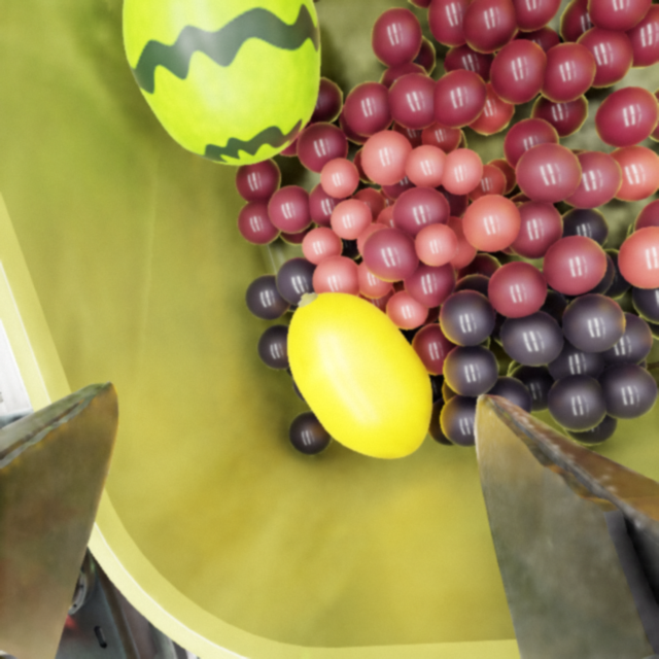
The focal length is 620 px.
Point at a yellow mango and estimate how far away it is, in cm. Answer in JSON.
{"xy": [372, 363], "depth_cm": 24.4}
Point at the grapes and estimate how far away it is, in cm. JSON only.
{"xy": [565, 302], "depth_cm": 25.8}
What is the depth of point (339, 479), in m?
0.290
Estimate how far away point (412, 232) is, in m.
0.249
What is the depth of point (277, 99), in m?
0.216
